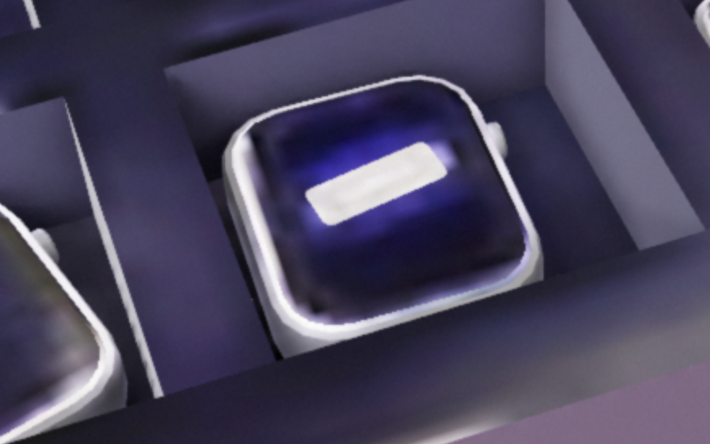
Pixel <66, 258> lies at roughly 31.4 cm from the camera.
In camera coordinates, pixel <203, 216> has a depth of 28.2 cm.
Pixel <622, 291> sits 26.7 cm from the camera.
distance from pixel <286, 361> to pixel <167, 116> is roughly 4.9 cm
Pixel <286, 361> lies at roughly 26.4 cm from the camera.
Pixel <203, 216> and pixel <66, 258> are 4.0 cm apart.
